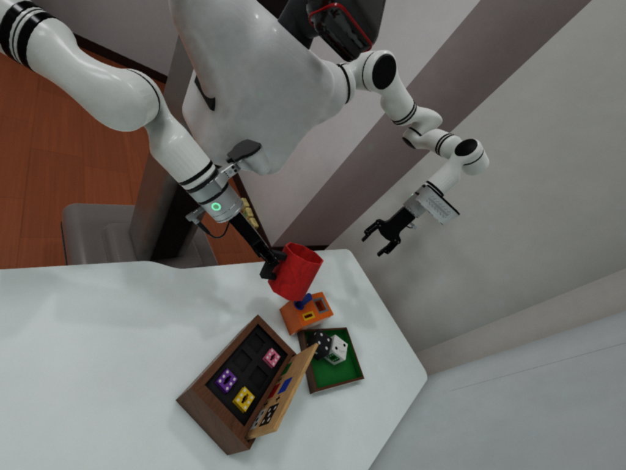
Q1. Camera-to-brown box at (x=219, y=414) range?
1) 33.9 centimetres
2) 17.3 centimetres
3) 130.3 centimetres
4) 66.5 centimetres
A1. 1

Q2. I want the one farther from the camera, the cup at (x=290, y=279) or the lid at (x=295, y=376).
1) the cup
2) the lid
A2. 1

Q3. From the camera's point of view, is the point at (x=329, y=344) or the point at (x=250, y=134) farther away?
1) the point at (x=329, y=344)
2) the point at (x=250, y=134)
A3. 1

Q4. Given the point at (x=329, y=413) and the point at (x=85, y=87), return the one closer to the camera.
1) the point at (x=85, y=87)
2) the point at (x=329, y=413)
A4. 1

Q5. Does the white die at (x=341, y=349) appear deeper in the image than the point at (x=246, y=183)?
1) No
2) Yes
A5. 1

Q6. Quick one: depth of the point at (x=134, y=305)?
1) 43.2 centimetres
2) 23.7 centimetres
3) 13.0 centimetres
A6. 1

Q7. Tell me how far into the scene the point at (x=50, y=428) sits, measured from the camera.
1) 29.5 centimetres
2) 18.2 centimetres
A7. 1

